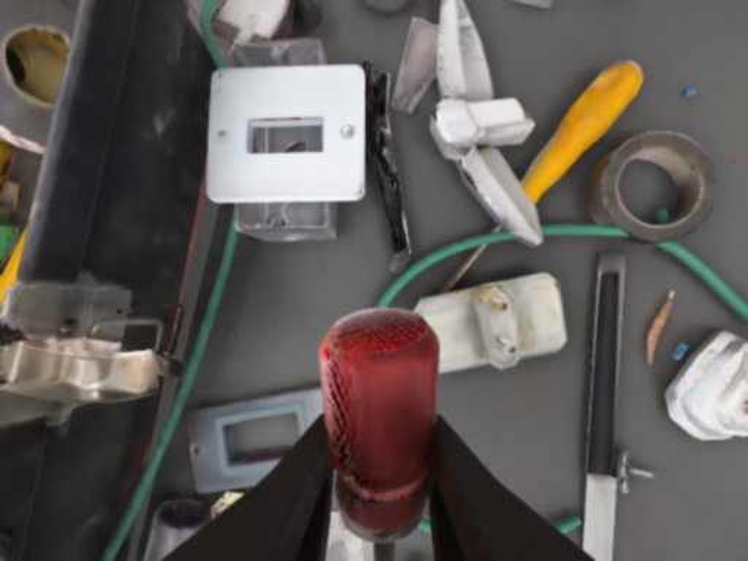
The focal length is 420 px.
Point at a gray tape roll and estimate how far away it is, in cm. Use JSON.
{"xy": [694, 167], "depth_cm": 21.3}
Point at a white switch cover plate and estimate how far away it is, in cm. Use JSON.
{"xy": [278, 98], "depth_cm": 20.0}
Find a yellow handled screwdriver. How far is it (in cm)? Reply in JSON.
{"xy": [602, 94], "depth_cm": 21.5}
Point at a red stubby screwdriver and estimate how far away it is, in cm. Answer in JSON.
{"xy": [396, 440], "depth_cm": 8.7}
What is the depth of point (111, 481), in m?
0.199
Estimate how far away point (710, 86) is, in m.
0.234
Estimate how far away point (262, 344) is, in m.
0.244
